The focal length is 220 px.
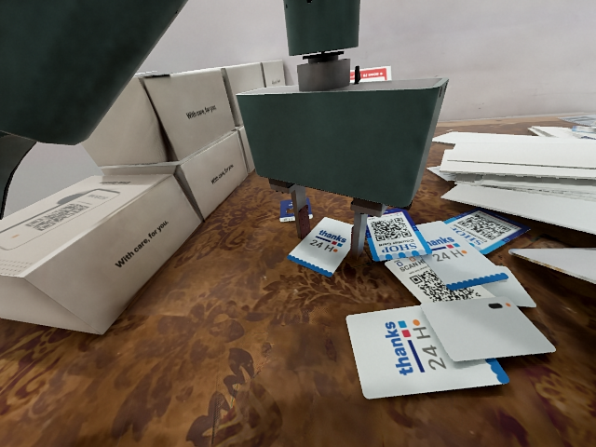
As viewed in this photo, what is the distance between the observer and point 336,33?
0.128 metres

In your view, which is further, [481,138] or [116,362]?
[481,138]

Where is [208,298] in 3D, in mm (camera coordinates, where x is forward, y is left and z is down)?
(212, 86, 72)

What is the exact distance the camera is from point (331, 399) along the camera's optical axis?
0.457 feet

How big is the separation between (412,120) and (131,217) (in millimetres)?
254

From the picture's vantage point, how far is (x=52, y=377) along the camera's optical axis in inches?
6.65

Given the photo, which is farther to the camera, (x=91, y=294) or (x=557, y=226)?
(x=557, y=226)

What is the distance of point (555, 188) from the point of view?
247mm

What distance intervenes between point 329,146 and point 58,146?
1.298 meters

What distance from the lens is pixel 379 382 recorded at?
0.462 feet

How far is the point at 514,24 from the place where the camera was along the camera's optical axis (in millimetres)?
469

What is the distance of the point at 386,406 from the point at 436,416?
0.088 feet

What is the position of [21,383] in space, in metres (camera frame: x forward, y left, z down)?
(0.168, 0.209, 0.121)

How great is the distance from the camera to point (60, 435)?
14.0cm

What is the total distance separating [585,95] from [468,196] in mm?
575

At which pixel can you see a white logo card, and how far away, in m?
(337, 237), 0.260 m

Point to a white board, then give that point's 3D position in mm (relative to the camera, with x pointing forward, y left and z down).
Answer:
[586, 258], at (178, -232, 28)

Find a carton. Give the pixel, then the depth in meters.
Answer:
(117, 225), 0.208 meters

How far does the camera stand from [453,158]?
331mm

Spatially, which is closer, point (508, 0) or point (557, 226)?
point (557, 226)
